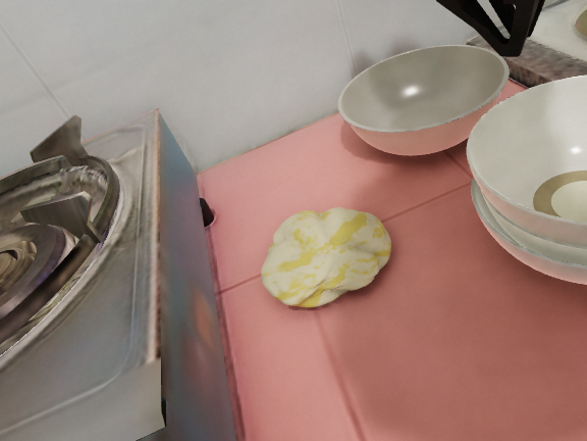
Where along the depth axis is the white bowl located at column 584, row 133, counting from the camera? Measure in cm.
I'd estimate 27.3 cm.
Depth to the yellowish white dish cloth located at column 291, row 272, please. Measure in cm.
I'd say 31.1 cm.
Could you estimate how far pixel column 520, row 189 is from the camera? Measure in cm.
Around 27.1 cm.
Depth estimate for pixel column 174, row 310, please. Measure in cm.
The camera is 23.5 cm from pixel column 174, row 310.
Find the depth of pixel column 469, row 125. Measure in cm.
It's 35.0 cm away.
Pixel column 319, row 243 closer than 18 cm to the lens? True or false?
False
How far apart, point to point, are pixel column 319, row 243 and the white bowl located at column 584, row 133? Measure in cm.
It's about 19.1 cm.
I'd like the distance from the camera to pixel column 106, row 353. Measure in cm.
About 21.1 cm from the camera.
